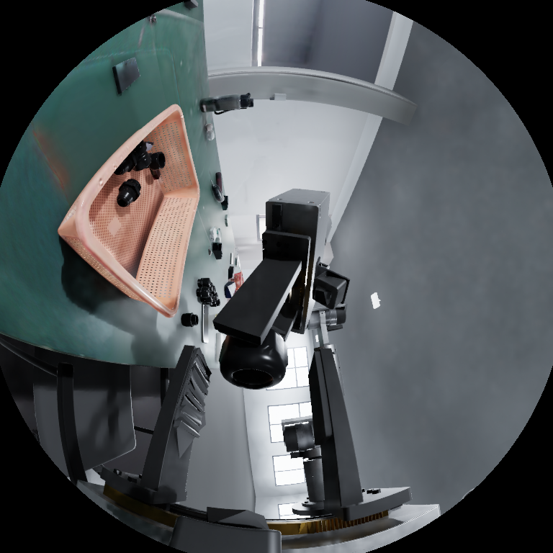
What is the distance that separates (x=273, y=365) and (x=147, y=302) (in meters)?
0.215

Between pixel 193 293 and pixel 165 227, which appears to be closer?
pixel 165 227

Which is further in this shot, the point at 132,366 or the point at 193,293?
the point at 132,366

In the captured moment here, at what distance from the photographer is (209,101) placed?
0.589 meters

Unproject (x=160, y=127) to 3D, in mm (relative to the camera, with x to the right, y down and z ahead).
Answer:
(-237, -305, 282)

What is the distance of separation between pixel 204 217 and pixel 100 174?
2.526 feet

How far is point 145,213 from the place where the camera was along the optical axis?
1.142ft

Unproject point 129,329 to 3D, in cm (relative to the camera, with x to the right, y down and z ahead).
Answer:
(-26.4, 9.5, 28.3)

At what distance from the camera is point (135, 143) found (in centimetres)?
16.5

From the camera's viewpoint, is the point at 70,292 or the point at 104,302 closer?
the point at 70,292

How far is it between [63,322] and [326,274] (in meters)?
0.308

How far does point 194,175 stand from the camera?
41.8 centimetres

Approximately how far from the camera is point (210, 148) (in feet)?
2.884

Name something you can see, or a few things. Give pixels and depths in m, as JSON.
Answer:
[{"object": "orange plastic basket", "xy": [119, 245], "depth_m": 0.263}]

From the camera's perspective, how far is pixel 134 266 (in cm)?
31.2

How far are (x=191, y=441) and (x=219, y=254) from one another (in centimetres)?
102.1

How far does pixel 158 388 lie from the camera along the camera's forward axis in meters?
1.370

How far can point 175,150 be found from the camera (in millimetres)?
343
